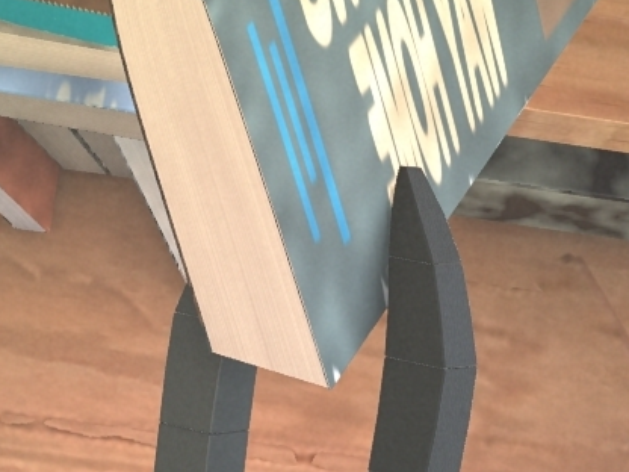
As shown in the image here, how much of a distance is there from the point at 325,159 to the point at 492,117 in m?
0.08

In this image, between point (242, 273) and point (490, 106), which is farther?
point (490, 106)

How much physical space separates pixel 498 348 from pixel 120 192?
0.20 metres

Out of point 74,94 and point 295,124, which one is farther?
point 74,94

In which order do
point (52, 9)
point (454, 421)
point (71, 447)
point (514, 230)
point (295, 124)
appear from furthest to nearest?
point (514, 230) → point (71, 447) → point (52, 9) → point (454, 421) → point (295, 124)

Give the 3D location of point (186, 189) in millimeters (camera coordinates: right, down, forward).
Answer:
(-28, -10, 591)

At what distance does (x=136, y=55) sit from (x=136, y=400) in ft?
2.31

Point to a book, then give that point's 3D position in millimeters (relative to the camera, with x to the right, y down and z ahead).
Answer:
(76, 108), at (-80, -43, 902)

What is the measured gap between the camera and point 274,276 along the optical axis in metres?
0.60

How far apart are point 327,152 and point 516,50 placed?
92 millimetres

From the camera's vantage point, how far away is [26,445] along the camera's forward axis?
49.03 inches

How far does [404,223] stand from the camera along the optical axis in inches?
24.49

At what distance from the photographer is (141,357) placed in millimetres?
1272

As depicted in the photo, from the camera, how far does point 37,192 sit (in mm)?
1282

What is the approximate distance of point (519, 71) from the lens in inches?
26.52

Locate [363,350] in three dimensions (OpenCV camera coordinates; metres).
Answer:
(0.024, 0.055, 1.291)

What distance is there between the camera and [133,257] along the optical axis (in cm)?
129.3

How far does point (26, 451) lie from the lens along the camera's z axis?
1.24m
